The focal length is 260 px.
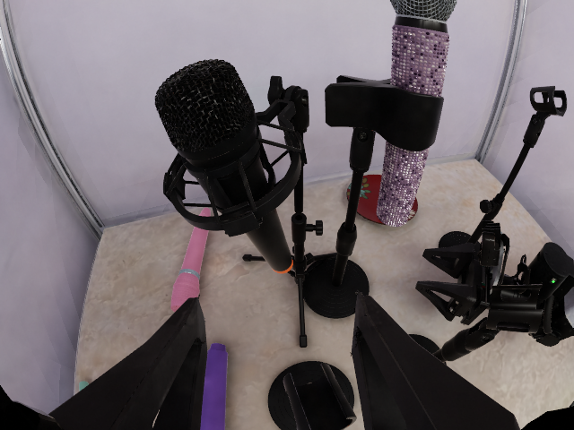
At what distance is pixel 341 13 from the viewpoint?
1.182ft

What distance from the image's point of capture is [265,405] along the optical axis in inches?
10.86

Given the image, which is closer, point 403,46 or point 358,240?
point 403,46

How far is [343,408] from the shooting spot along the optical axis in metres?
0.115

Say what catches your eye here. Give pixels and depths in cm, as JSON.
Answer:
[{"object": "black tripod stand", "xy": [238, 217], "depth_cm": 13.4}, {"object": "black microphone", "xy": [226, 119], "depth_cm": 11.3}]

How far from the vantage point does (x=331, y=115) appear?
0.189 meters

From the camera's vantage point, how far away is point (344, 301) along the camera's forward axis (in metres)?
0.371

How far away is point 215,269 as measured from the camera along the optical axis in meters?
0.437

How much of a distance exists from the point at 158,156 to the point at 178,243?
18.8cm

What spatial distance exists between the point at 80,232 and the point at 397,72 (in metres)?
0.673

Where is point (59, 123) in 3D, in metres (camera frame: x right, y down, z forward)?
(-0.463, -0.187, 0.350)

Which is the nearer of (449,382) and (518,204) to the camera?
(449,382)

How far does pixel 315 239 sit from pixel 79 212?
554mm

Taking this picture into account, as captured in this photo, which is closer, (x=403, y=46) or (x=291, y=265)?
(x=403, y=46)

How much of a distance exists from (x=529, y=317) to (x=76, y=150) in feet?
2.345

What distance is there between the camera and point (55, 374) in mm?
256

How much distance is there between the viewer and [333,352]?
1.072 ft

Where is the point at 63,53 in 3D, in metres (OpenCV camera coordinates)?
(-0.403, -0.292, 0.266)
